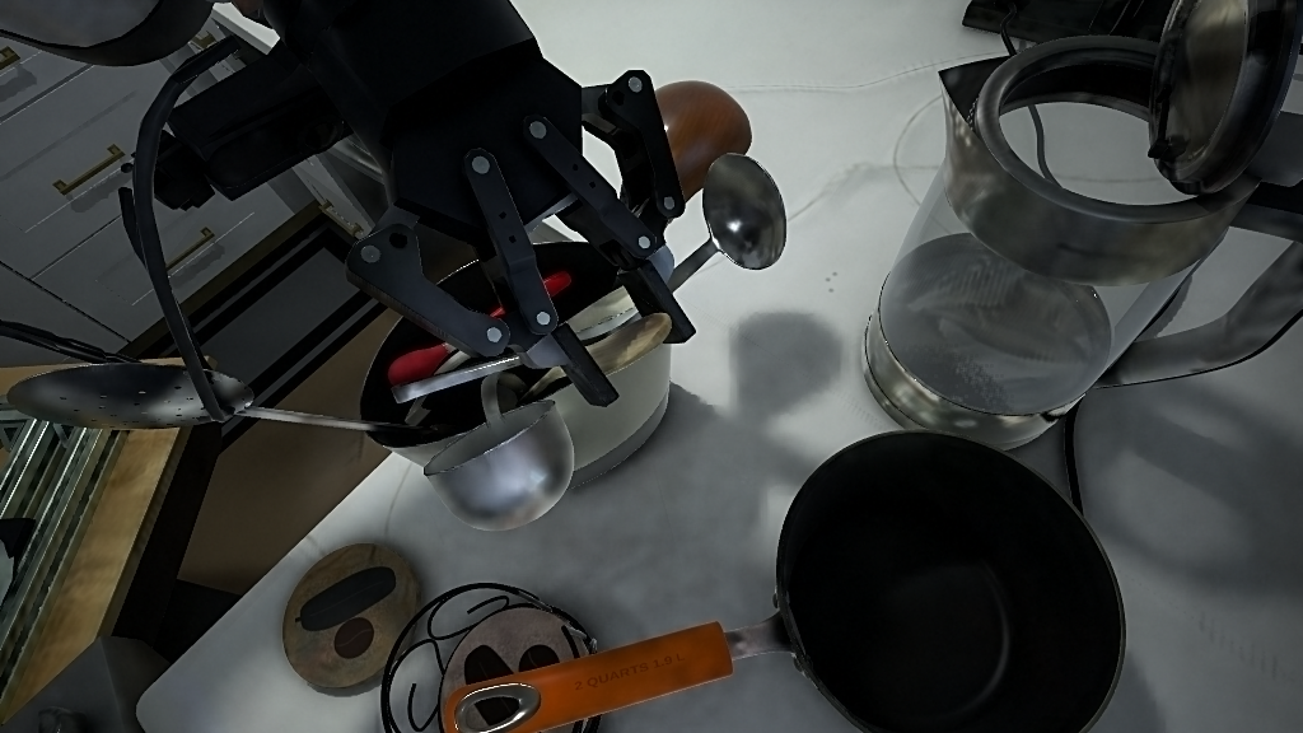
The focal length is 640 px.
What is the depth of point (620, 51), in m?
0.751
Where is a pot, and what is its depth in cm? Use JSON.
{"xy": [943, 608], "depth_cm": 42.9}
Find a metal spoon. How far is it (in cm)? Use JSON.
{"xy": [759, 206], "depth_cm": 34.9}
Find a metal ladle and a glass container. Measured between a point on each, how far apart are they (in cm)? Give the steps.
Metal ladle: at (519, 477), depth ≈ 27.0 cm
Glass container: at (1185, 140), depth ≈ 28.6 cm
Gap across the image ≈ 32.8 cm
Depth gap = 28.6 - 27.0 = 1.6 cm
Straight-line distance = √(gap across the image² + depth gap²) = √(32.8² + 1.6²) = 32.8 cm
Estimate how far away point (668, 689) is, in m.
0.308
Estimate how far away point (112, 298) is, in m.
1.575
